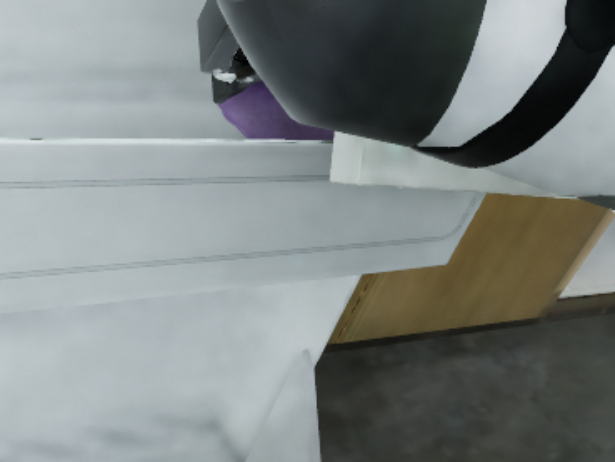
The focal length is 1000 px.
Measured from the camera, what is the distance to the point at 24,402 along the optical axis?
0.744 m

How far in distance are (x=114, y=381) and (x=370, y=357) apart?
1.999 ft

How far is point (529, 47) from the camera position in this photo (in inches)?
8.17

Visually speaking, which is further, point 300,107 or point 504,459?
point 504,459

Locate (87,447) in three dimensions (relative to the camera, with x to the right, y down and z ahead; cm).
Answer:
(-16.6, 16.5, 80.1)

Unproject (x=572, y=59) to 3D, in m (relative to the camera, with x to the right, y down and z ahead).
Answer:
(0.057, -0.037, 0.210)

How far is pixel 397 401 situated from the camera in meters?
1.294

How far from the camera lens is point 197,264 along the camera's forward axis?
477 millimetres

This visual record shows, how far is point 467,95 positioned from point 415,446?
3.528 feet

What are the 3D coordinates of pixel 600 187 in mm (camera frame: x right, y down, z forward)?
(75, -11, 249)

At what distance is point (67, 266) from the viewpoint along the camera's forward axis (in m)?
0.437

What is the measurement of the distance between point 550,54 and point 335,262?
32.8 cm

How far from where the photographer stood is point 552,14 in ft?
0.672

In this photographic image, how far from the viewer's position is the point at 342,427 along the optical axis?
1225mm

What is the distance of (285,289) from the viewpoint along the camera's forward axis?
769 millimetres

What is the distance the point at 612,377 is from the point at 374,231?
1091 millimetres

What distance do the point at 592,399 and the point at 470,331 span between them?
20.7cm

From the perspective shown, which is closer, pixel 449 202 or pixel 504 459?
pixel 449 202

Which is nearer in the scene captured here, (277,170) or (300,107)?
(300,107)

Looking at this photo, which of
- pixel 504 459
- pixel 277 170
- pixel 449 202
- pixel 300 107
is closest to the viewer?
pixel 300 107

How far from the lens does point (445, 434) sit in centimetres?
127.9

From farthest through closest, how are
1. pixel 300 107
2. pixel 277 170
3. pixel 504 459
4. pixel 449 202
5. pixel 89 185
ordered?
pixel 504 459 → pixel 449 202 → pixel 277 170 → pixel 89 185 → pixel 300 107

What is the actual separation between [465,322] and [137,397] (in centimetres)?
66.2
